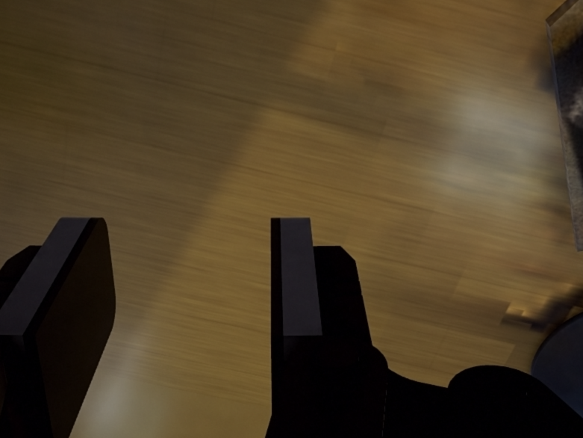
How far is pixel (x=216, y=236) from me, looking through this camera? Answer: 137 cm
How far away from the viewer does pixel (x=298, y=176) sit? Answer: 129 cm
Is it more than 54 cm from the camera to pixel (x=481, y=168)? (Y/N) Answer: Y
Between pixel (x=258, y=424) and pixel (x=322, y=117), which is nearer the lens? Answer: pixel (x=322, y=117)
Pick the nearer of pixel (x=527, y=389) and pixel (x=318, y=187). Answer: pixel (x=527, y=389)
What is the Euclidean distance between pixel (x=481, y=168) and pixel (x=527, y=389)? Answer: 122 cm
